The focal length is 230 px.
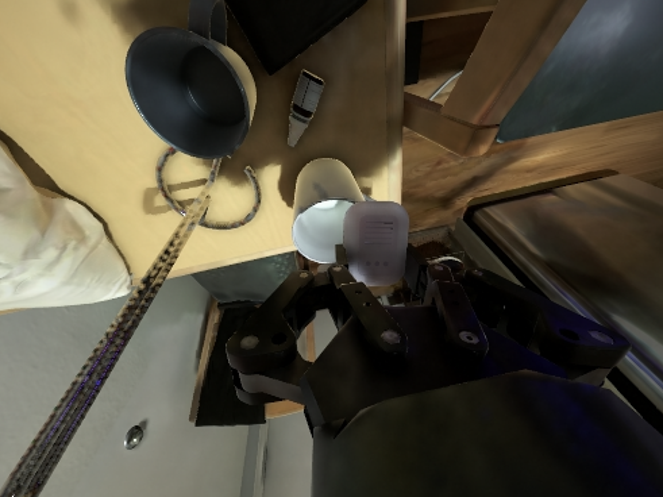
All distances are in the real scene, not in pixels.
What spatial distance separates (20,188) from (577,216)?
5.383ft

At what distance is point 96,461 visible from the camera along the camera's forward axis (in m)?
0.611

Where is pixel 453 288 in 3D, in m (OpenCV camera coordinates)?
(0.053, 0.018, 0.099)

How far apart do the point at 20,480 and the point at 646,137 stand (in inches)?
85.08

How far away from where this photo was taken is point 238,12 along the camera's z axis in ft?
0.640

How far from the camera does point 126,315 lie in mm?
151

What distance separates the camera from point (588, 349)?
2.96 inches

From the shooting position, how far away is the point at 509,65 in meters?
0.182

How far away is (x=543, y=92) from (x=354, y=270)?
0.395m

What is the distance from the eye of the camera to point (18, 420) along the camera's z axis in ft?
1.610

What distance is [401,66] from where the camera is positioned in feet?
0.835

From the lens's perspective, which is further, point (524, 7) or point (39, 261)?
point (39, 261)

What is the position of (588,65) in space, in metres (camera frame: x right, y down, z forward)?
(0.335, -0.238, 0.304)

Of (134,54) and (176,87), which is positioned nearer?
(134,54)

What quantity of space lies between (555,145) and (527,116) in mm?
1223

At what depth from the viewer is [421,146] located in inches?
43.09

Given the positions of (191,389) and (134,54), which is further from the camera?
(191,389)
